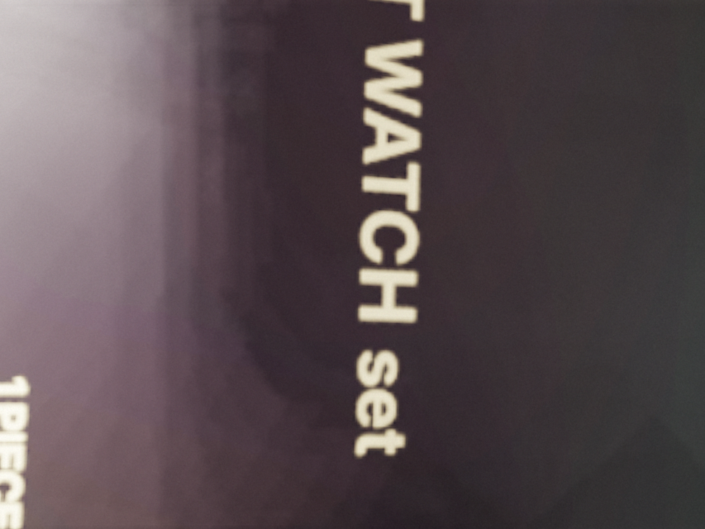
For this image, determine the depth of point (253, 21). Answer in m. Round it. about 0.09 metres
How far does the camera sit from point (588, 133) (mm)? about 102 millimetres
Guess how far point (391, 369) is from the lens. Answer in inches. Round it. about 4 inches
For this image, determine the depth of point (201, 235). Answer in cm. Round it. about 9 centimetres
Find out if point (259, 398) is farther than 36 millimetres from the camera yes
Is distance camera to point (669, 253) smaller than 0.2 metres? yes
